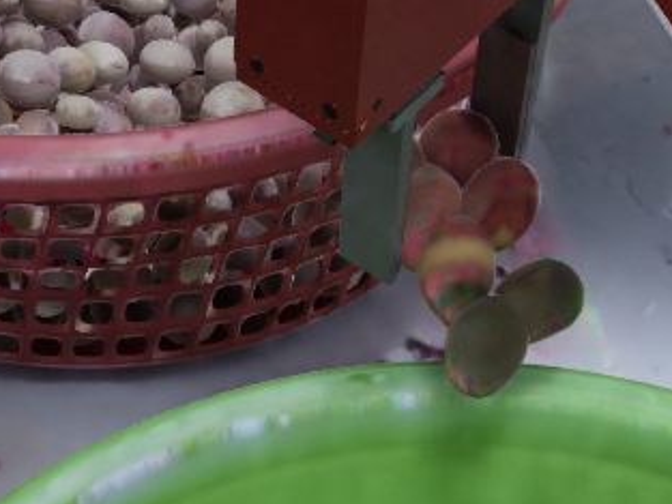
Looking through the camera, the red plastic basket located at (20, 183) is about 996 mm away.
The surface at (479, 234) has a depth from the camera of 925 mm.
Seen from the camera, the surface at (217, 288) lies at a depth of 1082 mm.
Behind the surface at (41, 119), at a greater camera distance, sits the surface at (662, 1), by 754 mm.
